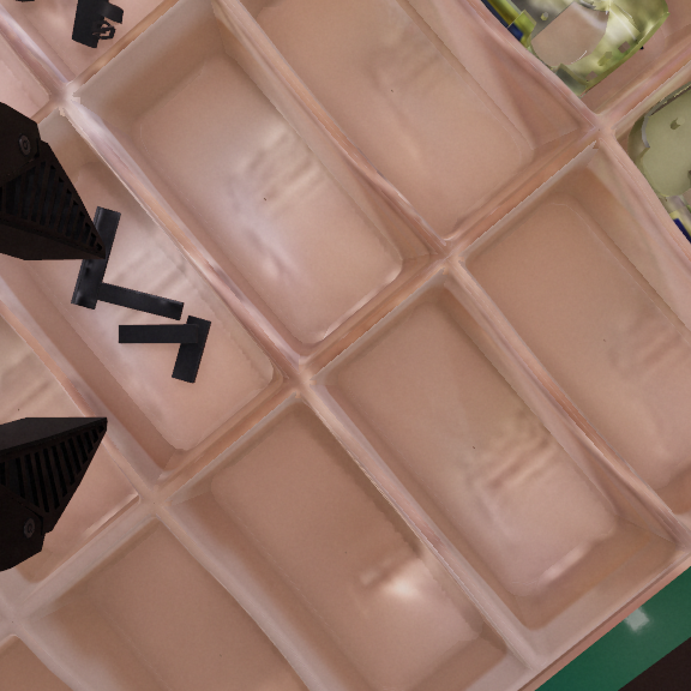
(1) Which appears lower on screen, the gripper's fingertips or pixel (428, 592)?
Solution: pixel (428, 592)
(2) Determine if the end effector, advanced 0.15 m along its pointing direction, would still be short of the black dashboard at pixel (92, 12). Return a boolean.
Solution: false
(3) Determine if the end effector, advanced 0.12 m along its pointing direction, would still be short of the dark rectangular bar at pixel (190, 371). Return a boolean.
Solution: false
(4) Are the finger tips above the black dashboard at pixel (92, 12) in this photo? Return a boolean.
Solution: false
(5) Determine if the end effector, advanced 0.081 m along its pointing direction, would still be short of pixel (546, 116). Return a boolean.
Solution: false
